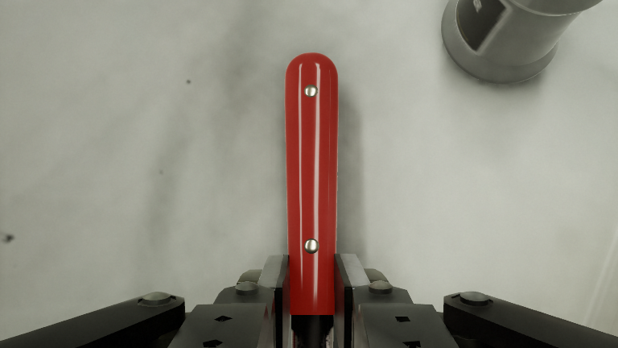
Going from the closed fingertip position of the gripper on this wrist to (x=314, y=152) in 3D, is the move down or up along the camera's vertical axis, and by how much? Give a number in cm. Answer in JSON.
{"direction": "up", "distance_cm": 4.2}

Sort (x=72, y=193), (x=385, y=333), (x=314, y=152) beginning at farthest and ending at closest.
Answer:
(x=72, y=193), (x=314, y=152), (x=385, y=333)

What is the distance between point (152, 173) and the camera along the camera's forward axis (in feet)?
0.58

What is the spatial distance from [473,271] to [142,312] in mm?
116

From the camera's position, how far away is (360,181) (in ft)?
0.57

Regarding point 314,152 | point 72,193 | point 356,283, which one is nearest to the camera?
point 356,283

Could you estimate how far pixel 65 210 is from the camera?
17.4 centimetres

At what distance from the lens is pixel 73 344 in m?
0.08

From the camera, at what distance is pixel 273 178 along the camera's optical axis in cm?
17.5

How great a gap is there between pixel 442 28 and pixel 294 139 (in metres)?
0.08

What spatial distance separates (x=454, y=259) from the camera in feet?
0.55

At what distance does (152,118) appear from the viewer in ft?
0.59

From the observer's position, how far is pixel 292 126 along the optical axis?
0.15 meters

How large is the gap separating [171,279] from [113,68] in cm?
8.4

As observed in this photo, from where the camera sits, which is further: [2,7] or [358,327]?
[2,7]

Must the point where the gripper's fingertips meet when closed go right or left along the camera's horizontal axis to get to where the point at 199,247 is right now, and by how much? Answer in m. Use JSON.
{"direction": "left", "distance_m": 0.040}

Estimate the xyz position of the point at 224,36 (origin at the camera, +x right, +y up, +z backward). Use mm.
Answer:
(-33, 53, -187)

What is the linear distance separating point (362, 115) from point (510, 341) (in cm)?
10.9

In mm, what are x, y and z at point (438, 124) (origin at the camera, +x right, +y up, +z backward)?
(48, 18, -178)

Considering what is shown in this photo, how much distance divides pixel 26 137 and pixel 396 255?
14.2 cm

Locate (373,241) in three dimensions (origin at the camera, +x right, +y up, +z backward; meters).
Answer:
(0.023, -0.023, -0.169)

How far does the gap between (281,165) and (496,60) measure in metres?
0.09

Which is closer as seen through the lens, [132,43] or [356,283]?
[356,283]

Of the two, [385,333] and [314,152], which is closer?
[385,333]

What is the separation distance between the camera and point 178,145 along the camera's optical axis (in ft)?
0.58

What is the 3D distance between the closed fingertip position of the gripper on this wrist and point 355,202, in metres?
0.04

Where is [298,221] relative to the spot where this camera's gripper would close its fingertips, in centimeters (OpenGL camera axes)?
(-0.4, 2.1, 0.2)
